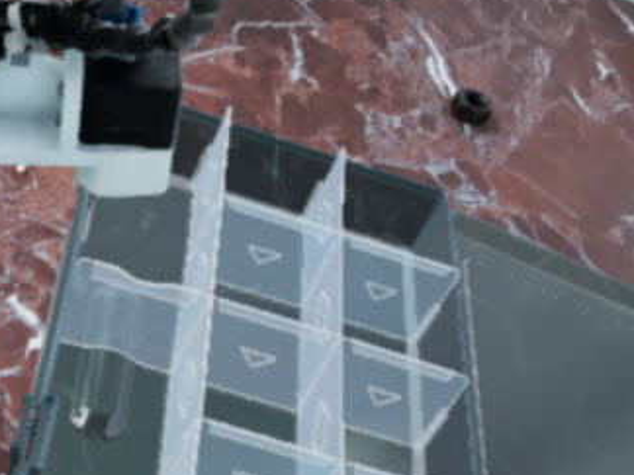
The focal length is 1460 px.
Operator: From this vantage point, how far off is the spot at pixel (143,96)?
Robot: Approx. 440 mm
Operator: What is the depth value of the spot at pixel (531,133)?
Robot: Approx. 979 mm
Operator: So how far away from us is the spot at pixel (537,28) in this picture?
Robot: Approx. 1092 mm
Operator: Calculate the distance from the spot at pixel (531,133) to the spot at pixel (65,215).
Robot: Approx. 363 mm
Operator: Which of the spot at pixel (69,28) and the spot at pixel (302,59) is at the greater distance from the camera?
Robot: The spot at pixel (302,59)
